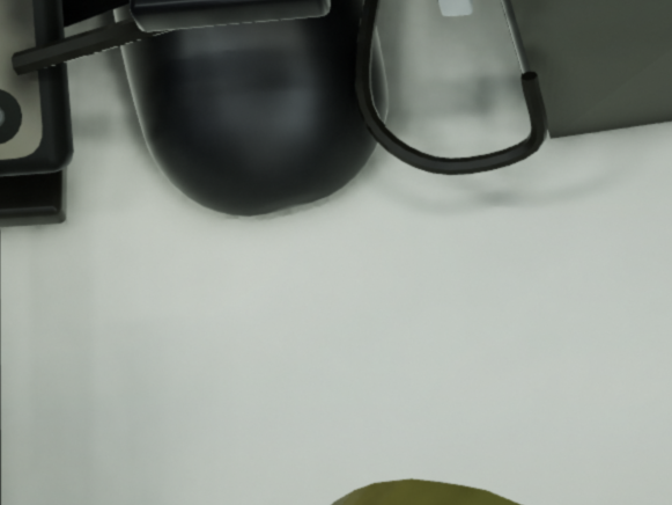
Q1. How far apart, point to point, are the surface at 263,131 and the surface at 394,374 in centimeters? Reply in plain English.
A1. Straight-line distance, the surface at 263,131 to the surface at 394,374: 6.4 cm.

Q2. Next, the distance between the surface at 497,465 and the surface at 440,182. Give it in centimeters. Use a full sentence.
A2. In the real scene, the surface at 497,465 and the surface at 440,182 are separated by 7.2 cm, point to point.

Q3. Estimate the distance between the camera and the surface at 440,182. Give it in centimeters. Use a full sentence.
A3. From where the picture was taken, the surface at 440,182 is about 98.0 cm away.

